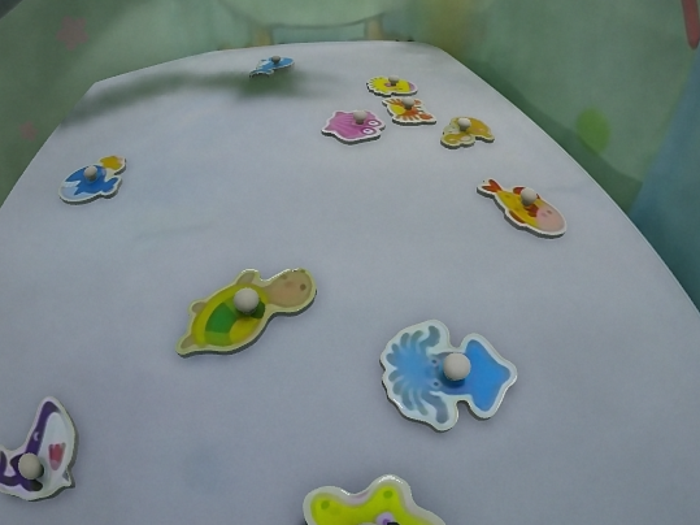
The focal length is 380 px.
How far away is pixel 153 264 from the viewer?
0.211m

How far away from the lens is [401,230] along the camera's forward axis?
0.236 metres

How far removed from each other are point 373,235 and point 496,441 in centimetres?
13.6

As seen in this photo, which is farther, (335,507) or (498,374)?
(498,374)

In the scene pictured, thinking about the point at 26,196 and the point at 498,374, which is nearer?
the point at 498,374

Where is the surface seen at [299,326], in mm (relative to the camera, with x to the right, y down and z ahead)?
(-25, 32, 186)

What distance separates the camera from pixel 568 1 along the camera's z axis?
0.947 feet

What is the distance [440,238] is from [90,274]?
0.731 ft

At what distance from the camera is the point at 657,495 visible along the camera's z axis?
11.9 centimetres

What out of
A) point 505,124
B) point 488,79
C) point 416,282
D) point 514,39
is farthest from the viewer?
point 488,79

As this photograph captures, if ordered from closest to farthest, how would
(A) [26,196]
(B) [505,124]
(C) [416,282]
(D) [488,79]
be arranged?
1. (C) [416,282]
2. (A) [26,196]
3. (B) [505,124]
4. (D) [488,79]

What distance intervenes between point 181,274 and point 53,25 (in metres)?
0.540

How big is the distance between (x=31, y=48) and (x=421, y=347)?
2.264 ft

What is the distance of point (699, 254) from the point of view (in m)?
0.209

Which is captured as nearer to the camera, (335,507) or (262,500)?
(335,507)

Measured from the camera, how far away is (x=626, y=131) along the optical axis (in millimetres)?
282

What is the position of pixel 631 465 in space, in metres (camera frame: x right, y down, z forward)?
(0.138, 0.097, 0.132)

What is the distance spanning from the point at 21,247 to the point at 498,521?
348mm

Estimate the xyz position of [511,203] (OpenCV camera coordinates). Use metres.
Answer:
(0.114, -0.042, 0.254)

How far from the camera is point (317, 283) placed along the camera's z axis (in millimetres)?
205

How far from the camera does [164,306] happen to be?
0.626 feet

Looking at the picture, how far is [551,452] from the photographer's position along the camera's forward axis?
0.465ft

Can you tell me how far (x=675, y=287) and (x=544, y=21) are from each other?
31.8 centimetres
